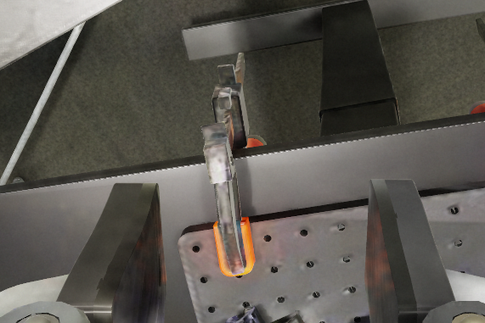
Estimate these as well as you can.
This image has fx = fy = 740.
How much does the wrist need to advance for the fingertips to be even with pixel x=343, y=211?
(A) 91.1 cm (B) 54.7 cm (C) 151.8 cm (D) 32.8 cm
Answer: D
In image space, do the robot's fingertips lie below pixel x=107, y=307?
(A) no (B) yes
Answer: A
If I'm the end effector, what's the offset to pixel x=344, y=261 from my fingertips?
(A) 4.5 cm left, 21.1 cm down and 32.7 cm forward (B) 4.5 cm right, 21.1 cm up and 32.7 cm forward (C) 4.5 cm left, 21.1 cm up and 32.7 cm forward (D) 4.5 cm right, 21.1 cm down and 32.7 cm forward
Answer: D
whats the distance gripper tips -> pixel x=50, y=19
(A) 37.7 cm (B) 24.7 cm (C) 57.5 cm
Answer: A
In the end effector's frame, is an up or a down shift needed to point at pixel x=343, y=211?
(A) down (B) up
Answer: A
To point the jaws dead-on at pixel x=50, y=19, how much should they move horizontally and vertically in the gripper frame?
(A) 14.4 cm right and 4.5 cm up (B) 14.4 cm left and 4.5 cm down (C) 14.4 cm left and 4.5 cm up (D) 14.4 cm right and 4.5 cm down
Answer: B
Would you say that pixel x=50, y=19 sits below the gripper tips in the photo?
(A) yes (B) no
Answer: B
